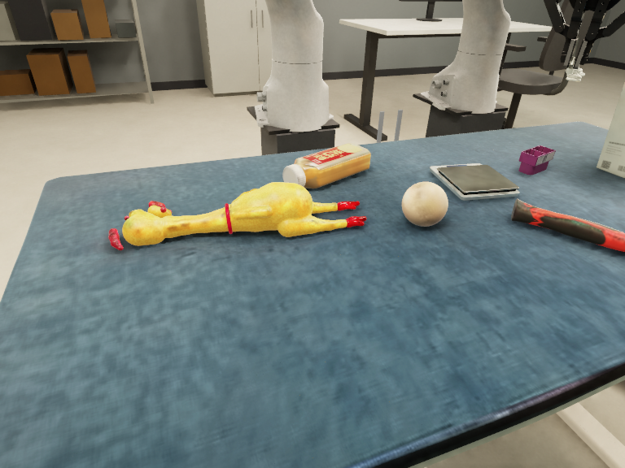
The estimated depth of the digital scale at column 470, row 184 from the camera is 67 cm.
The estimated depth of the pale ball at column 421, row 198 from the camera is 56 cm.
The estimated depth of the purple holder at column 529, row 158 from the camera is 74 cm.
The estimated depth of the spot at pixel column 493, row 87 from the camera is 107 cm.
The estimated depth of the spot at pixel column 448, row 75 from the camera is 110 cm.
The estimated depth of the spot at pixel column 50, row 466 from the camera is 29 cm.
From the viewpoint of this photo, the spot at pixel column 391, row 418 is 33 cm away.
